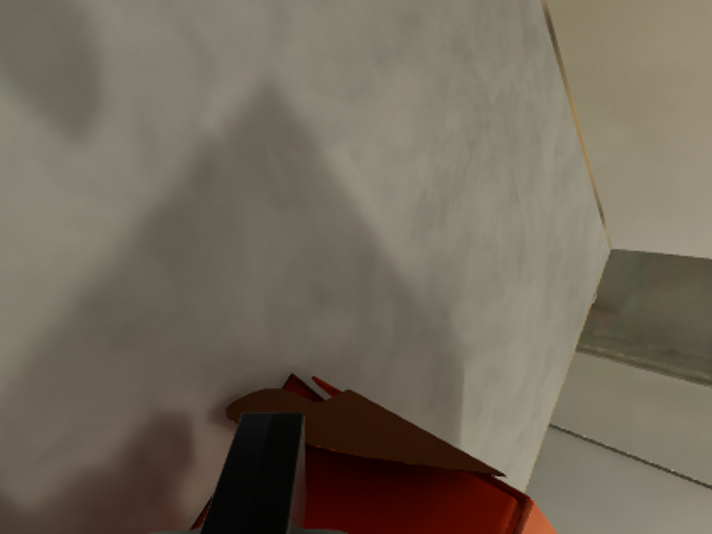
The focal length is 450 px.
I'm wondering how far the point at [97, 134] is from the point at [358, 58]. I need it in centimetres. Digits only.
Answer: 11.0
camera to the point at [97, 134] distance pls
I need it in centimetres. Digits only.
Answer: 12.1
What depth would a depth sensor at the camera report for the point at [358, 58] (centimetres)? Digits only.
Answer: 18.9
